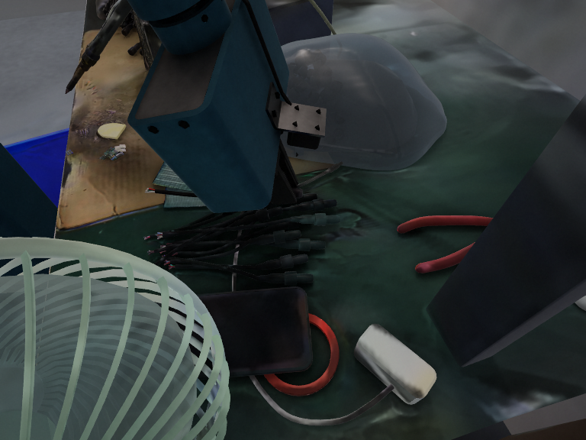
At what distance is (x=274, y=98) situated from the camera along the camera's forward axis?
0.23 m

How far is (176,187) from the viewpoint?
427 mm

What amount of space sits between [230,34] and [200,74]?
0.101 ft

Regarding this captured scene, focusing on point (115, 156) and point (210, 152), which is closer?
point (210, 152)

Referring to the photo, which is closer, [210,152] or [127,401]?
[127,401]

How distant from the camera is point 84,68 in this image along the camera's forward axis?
1.486ft

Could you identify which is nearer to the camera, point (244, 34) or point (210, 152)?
point (210, 152)

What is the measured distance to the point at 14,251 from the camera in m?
0.12

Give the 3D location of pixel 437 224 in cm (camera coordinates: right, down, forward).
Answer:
(16.8, 0.5, 39.1)

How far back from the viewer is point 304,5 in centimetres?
50.2

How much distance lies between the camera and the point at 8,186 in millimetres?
551

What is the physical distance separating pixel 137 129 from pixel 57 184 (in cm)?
144.7

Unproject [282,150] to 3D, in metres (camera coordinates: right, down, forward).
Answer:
(-0.009, -0.059, 0.288)

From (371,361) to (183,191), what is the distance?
0.972 feet

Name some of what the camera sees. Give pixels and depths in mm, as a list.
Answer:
- pale yellow sponge (112, 129): 503 mm
- desk fan (58, 347): 143 mm
- white charger (404, 375): 268 mm
- red tape roll (333, 341): 310 mm
- red handled pliers (444, 218): 389 mm

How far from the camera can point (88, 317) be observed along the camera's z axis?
0.12m

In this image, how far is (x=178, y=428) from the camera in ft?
0.51

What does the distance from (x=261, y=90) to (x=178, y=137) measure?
0.248ft
